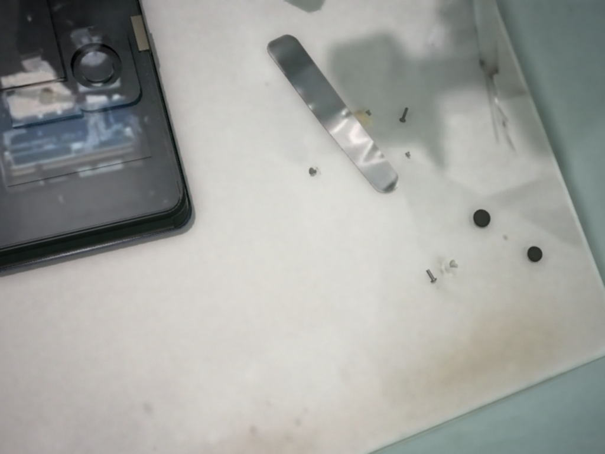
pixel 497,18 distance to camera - 46 cm
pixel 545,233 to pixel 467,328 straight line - 8 cm
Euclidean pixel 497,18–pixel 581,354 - 22 cm
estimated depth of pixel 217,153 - 40 cm
